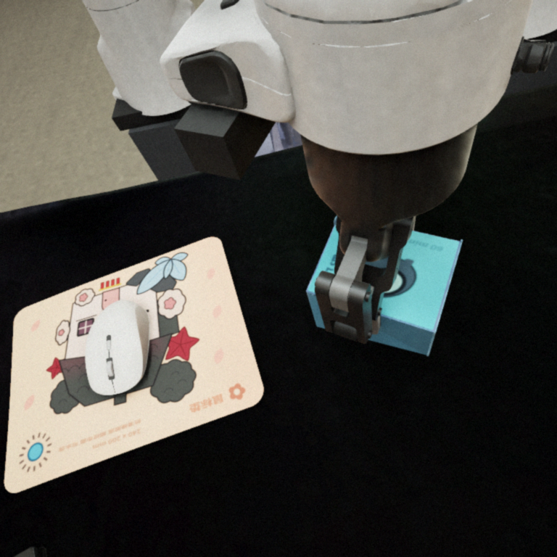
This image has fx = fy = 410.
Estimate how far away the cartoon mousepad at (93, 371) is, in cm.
42.8
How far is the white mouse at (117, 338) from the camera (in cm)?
42.8
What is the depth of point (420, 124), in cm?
13.1
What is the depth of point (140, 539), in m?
0.340
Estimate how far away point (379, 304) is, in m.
0.242
